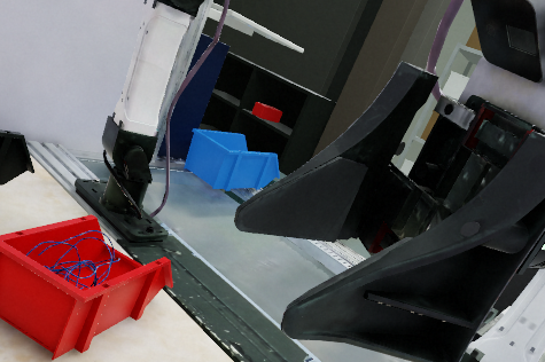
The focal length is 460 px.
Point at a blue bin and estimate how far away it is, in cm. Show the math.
Location: (231, 158)
Opposite edges: (187, 157), (278, 167)
Size in pixels = √((278 − 187)² + (167 − 157)²) = 92 px
True size ≈ 25.5 cm
Depth = focal length × true size / size in pixels = 460 × 25.5 / 92 = 127.5 cm
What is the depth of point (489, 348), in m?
0.449
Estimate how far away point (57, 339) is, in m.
0.452
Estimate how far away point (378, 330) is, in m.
0.195
